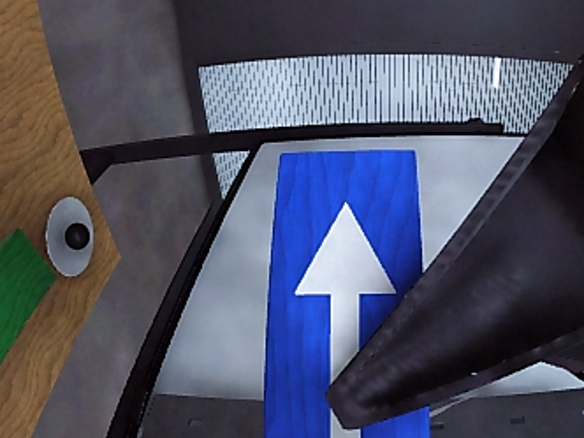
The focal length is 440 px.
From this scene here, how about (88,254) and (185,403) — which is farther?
(185,403)

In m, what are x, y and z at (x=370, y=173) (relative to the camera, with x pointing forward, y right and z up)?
(0.103, 0.018, 0.011)

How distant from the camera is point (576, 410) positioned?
0.894 ft

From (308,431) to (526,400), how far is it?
0.299 meters

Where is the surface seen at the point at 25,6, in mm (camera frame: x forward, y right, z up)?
(218, -170, 131)

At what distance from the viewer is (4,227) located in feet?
0.712

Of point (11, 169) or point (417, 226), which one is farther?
point (11, 169)

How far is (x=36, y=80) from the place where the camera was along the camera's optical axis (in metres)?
0.239

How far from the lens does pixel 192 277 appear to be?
1.794 feet

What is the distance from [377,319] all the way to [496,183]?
3.7 cm

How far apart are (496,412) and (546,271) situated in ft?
0.908

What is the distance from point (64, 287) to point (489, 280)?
273mm

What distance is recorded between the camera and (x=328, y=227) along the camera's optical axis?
99mm

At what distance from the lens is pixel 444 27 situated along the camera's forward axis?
1.720 metres

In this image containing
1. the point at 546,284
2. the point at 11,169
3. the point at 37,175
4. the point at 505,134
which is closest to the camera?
the point at 546,284

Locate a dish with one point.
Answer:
[74, 210]

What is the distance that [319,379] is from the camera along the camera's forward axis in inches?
3.33

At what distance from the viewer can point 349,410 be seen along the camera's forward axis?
79 millimetres
